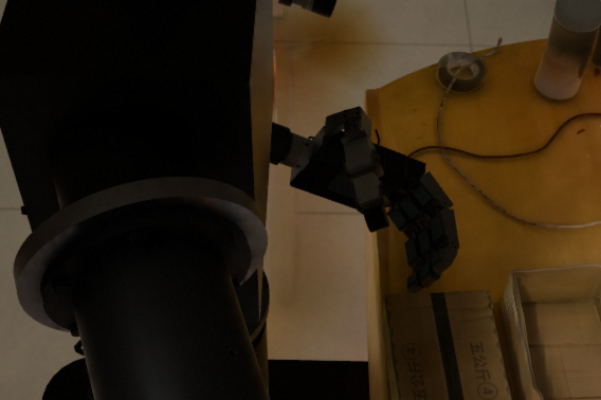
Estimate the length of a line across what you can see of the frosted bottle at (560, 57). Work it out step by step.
True size ≈ 6.9 cm
Edge pixels: (543, 52), (587, 65)
Size in the image = √((587 - 543)² + (65 - 52)²) = 46 px
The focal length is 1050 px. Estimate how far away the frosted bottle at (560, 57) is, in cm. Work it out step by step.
Depth = focal length × true size / size in the image = 1050 × 6.9 / 46 = 157.5 cm
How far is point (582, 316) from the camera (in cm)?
137.3
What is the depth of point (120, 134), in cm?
69.6
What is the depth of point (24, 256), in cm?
64.4
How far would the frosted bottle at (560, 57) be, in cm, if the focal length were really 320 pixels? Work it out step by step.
Depth = focal length × true size / size in the image = 320 × 6.9 / 46 = 48.0 cm
